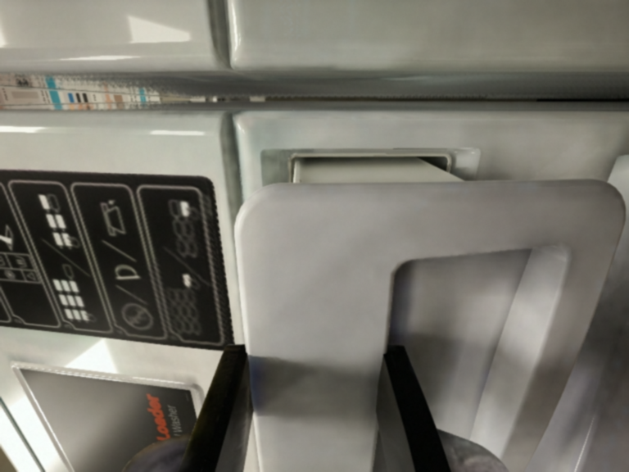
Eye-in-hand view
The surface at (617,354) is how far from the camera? Approximately 0.119 m.
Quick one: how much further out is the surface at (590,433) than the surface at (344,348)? Approximately 0.037 m.
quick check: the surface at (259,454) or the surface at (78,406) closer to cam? The surface at (259,454).
